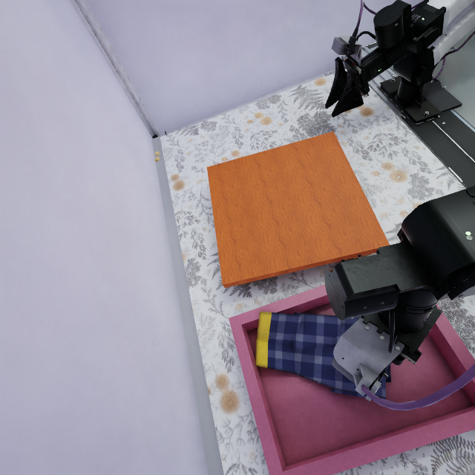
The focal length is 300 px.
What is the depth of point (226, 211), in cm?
74.5
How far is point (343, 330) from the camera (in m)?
0.588
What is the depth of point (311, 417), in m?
0.550
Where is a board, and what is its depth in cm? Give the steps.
Pixel: (256, 204)
Edges: (214, 225), (362, 190)
Span in the image = √((362 - 214)² + (225 - 190)²) = 152 px
Real span ≈ 35.6 cm
Depth = focal length · real span / span in the image = 300 · 35.6 / 152 = 70.3 cm
